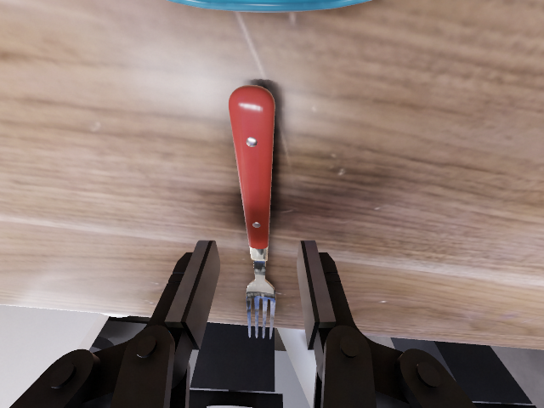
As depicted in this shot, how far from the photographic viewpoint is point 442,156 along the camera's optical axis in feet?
0.329

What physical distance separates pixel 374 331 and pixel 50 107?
289 mm

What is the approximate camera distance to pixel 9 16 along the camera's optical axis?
2.78 inches

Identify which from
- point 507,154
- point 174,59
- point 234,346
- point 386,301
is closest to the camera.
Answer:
point 174,59

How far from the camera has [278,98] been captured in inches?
3.35

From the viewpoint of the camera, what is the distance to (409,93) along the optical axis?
8.4cm

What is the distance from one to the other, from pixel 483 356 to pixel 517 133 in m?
0.622

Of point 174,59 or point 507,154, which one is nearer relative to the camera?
point 174,59

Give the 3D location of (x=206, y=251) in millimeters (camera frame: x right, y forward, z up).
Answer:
(-28, 87, -20)

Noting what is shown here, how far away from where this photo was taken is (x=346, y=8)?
69 mm

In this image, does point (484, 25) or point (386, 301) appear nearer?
point (484, 25)

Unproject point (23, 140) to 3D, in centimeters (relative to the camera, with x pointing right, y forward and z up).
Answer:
(-11.4, 9.6, 2.9)

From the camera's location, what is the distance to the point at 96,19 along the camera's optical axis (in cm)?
7.1

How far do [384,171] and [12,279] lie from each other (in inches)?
10.66

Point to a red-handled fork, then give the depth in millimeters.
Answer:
(250, 124), 77 millimeters

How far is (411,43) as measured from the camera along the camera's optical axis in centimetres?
7.5

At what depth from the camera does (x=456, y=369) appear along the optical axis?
0.425 metres

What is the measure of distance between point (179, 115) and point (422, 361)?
11.8 centimetres
